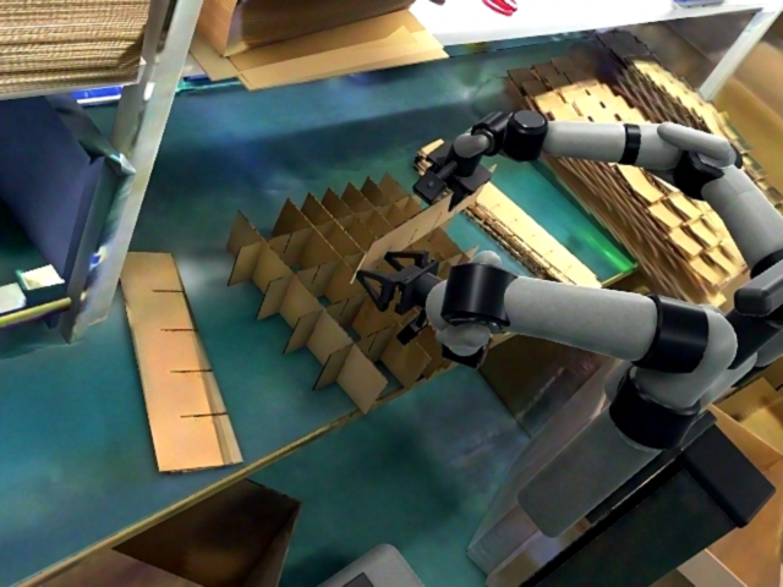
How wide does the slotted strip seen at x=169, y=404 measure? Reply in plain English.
A grasp on the slotted strip seen at x=169, y=404 requires a jaw opening of about 10 centimetres.
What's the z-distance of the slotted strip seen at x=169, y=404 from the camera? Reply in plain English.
Along the camera's viewing axis, the slotted strip seen at x=169, y=404 is 131 centimetres out.
